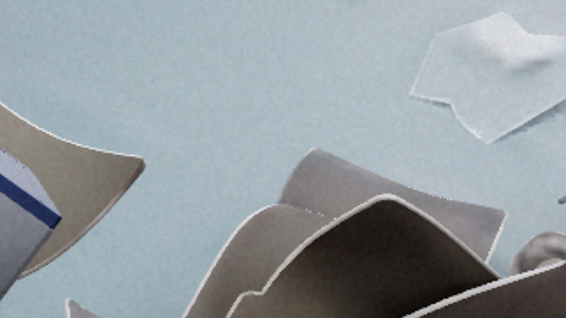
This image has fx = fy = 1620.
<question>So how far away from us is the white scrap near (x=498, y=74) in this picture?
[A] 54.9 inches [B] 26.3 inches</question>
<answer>A</answer>
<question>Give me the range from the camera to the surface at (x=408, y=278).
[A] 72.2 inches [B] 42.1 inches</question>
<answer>B</answer>
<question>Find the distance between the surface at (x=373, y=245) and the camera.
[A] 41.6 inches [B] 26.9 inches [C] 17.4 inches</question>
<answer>A</answer>
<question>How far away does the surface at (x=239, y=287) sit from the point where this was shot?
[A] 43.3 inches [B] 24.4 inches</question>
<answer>A</answer>
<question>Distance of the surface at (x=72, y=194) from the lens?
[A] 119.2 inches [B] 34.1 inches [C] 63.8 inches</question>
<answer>B</answer>
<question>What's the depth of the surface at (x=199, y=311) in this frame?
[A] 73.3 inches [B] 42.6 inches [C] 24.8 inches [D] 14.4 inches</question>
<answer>B</answer>
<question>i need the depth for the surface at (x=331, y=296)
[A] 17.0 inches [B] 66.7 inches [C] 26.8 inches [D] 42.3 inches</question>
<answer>D</answer>
